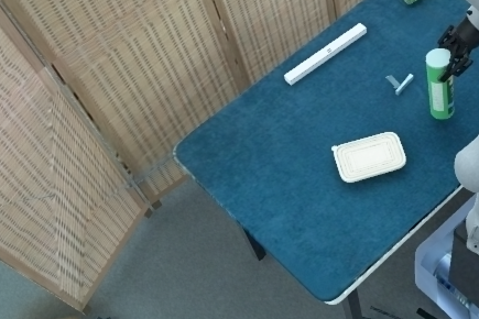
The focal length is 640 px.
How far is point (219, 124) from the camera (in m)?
1.94
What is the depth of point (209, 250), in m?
2.55
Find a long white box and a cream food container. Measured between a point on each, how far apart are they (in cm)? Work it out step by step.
Long white box: pixel (336, 45), depth: about 199.9 cm
Cream food container: pixel (384, 147), depth: about 178.2 cm
Gap across the image: about 37.5 cm
Depth gap = 199.9 - 178.2 = 21.7 cm
Distance = sqrt(gap across the image^2 + depth gap^2) = sqrt(37.5^2 + 21.7^2) = 43.3 cm
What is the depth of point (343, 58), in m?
2.00
